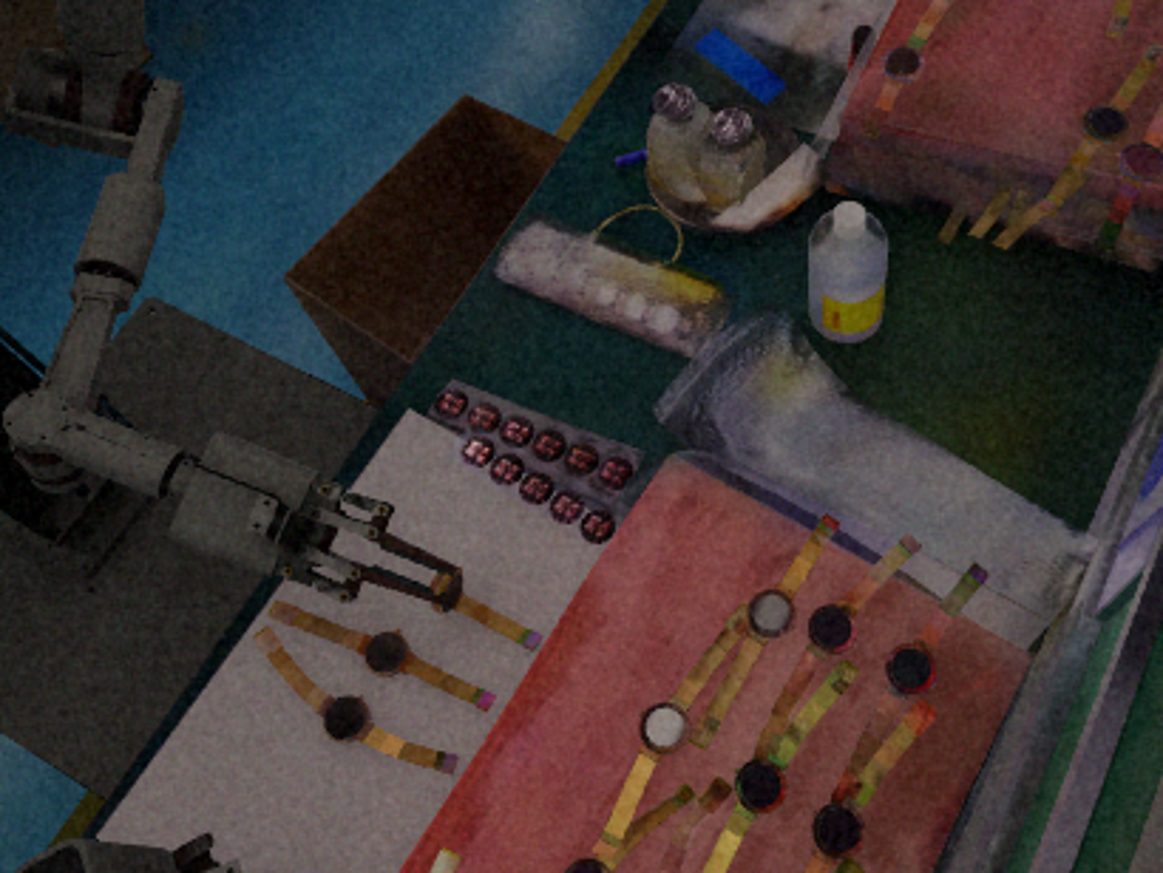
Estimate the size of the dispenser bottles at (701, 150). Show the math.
True span ≈ 12.7 cm
Edge pixels: (647, 127), (762, 177)
Span in the image = √((762 - 647)² + (177 - 127)²) = 125 px
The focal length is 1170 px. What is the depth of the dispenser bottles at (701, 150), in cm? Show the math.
Depth = focal length · true span / span in the image = 1170 · 12.7 / 125 = 118.9 cm
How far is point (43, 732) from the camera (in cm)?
137.9
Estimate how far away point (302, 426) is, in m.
1.543
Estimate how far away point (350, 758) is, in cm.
97.1
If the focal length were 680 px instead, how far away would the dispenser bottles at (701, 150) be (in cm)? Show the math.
Depth = focal length · true span / span in the image = 680 · 12.7 / 125 = 69.1 cm
